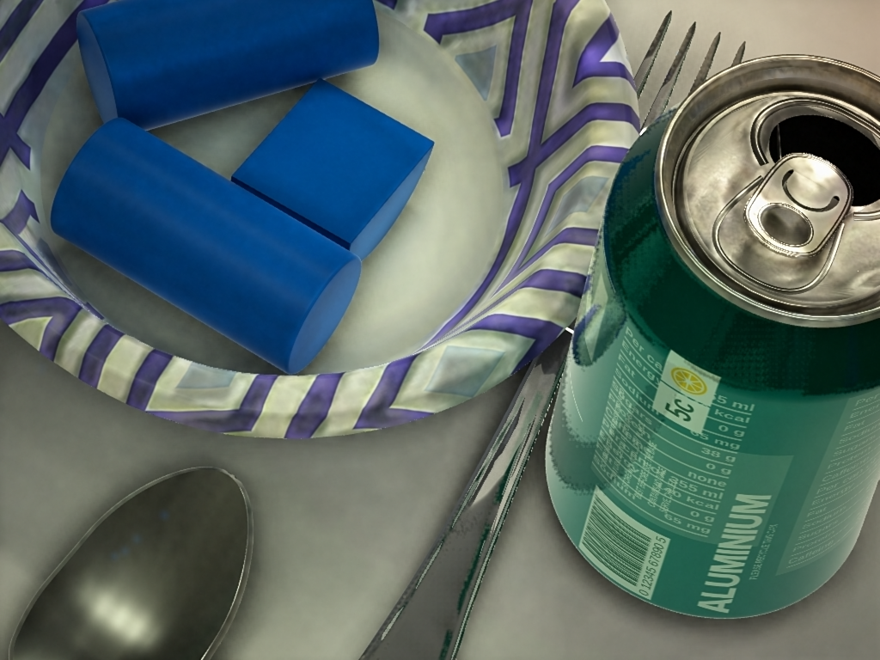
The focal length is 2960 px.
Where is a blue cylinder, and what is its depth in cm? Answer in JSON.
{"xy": [186, 247], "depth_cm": 60.2}
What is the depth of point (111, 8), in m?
0.626
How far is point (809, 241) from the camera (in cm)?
50.9
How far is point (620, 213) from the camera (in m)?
0.522
